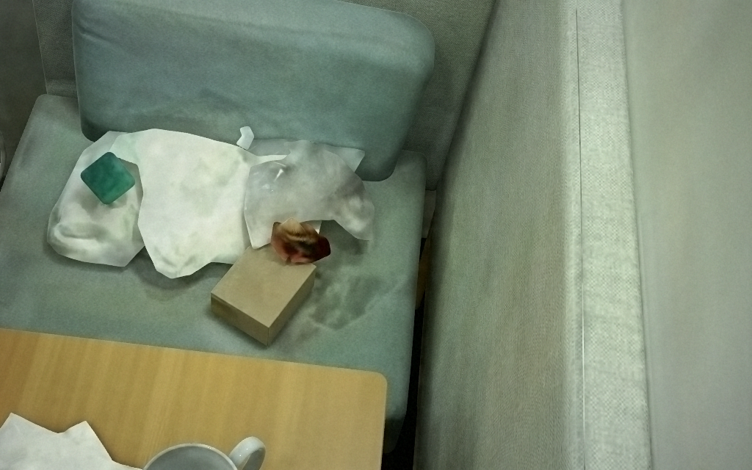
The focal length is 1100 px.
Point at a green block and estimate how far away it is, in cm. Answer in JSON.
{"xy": [112, 173], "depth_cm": 148.0}
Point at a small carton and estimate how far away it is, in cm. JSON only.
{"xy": [279, 289], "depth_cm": 147.6}
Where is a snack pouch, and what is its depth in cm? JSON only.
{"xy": [302, 239], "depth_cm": 146.6}
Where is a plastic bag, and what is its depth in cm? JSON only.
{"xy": [277, 187], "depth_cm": 148.7}
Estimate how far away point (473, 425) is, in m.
1.160
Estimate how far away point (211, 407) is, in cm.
110.2
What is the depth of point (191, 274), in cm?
148.1
